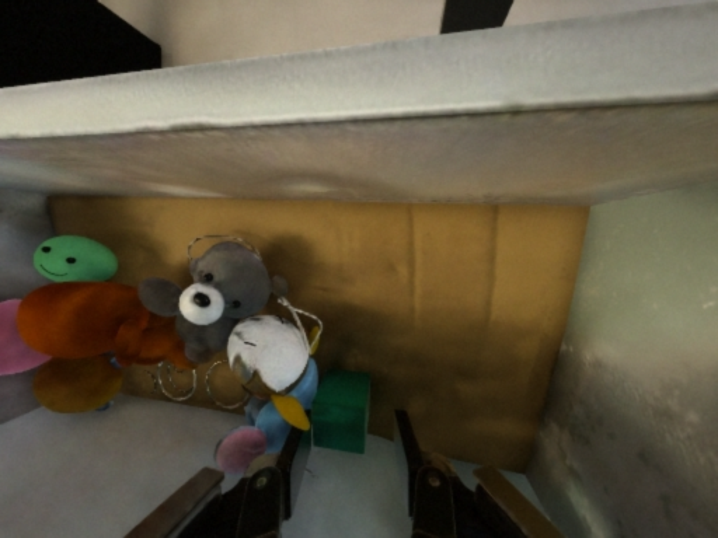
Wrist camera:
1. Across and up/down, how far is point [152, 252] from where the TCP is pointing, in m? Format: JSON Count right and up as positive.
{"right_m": -0.136, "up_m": 0.098}
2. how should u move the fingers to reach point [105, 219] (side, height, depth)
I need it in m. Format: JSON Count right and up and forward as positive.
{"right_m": -0.165, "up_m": 0.121, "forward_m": 0.019}
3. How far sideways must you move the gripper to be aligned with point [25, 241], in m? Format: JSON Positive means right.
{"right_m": -0.217}
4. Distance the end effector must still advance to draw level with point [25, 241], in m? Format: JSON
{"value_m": 0.018}
